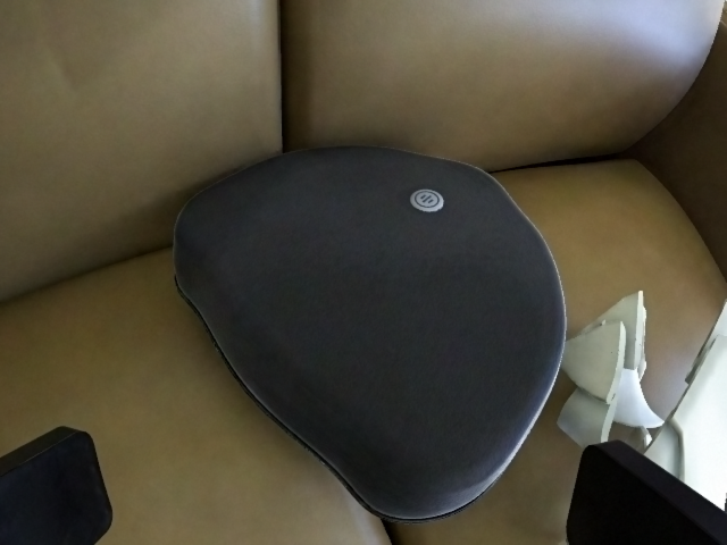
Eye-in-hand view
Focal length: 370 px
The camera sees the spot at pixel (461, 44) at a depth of 21cm.
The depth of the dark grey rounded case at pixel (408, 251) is 20cm.
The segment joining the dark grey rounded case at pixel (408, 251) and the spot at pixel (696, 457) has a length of 19cm.
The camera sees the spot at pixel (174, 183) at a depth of 24cm.
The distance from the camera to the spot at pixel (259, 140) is 25cm.
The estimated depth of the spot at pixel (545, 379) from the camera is 16cm.
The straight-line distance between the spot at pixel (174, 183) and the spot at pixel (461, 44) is 22cm.
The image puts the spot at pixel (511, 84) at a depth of 26cm.
